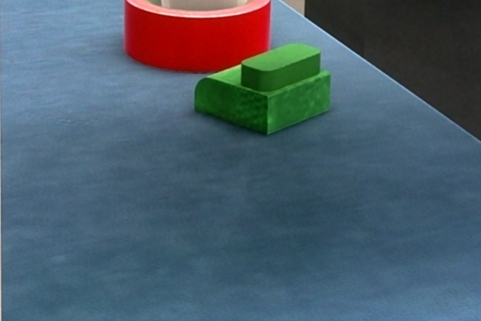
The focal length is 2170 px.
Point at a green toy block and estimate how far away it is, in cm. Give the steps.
Position in the image: (294, 74)
Edge pixels: (210, 115), (323, 70)
Size in the image = sqrt((323 - 210)**2 + (115 - 70)**2) = 122 px
Real size ~ 7.9 cm
Distance from the camera = focal length * real size / size in the image = 2170 * 7.9 / 122 = 140.5 cm
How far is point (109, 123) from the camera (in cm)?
137.4
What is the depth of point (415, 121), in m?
1.388
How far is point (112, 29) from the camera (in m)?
1.551
